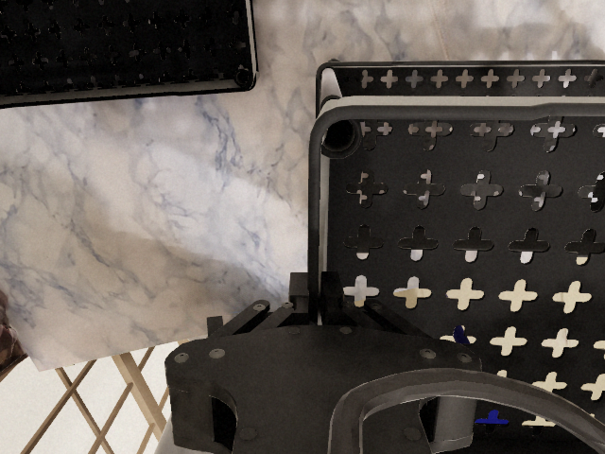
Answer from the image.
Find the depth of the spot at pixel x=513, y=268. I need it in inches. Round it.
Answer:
approx. 9 in
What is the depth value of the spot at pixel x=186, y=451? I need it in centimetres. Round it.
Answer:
approx. 36 cm
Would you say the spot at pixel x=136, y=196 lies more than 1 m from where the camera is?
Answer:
no
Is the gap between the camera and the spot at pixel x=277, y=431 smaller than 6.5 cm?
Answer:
no
